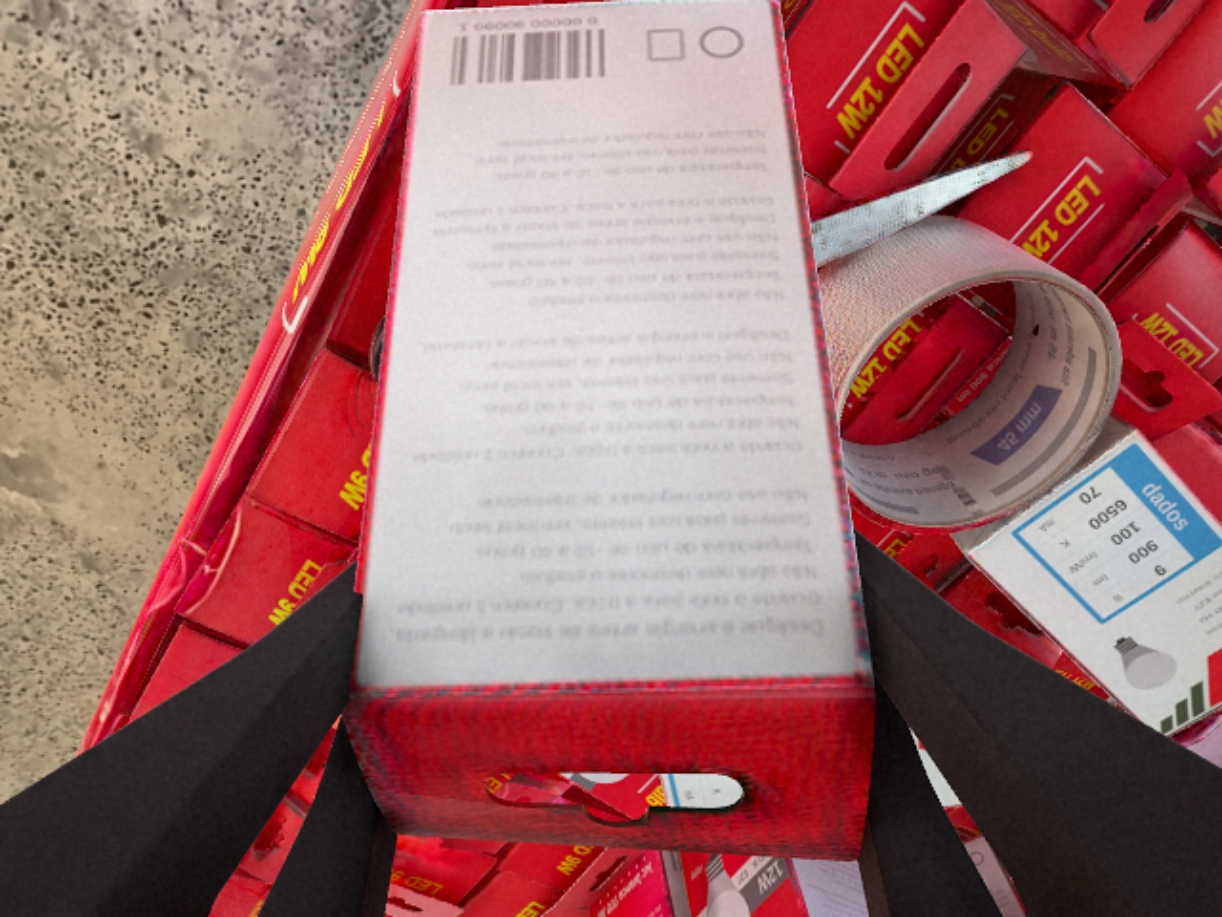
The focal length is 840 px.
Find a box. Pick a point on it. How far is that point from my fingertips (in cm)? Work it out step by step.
Where the fingertips would meet: pixel (615, 556), depth ≈ 11.9 cm
Box: pixel (571, 556), depth ≈ 9.5 cm
Forward = object depth - fingertip depth = 9.5 - 11.9 = -2.4 cm
Right of the fingertips ≈ -0.5 cm
Down from the fingertips ≈ -0.3 cm
Straight-line distance = sqrt(forward^2 + right^2 + down^2) = sqrt((-2.4)^2 + (-0.5)^2 + (-0.3)^2) = 2.5 cm
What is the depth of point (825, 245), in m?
0.24
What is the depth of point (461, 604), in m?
0.09
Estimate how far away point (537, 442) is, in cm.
10.1
